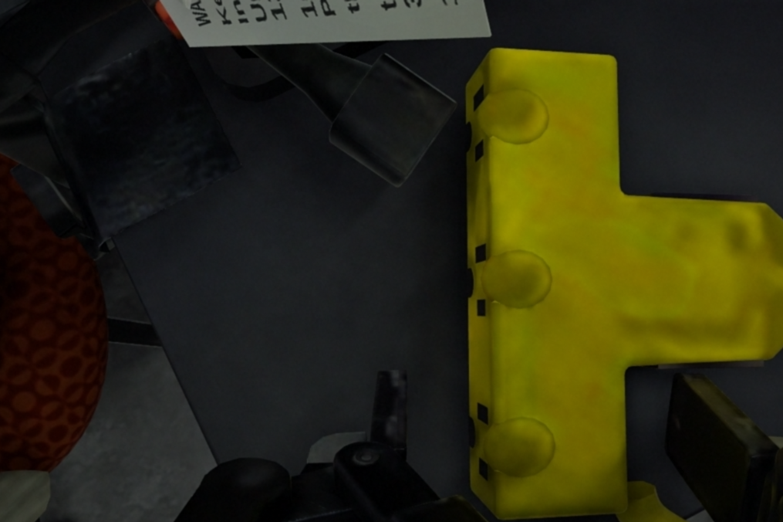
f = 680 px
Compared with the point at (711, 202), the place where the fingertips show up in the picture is lower.
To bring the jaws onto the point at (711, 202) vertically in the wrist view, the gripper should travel 4.8 cm up.
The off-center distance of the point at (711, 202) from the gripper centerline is 4.2 cm right.
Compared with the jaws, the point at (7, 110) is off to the left.
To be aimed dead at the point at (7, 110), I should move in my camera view up.
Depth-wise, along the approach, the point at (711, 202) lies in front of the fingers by 0.7 cm.
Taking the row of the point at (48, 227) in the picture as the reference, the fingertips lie below it.
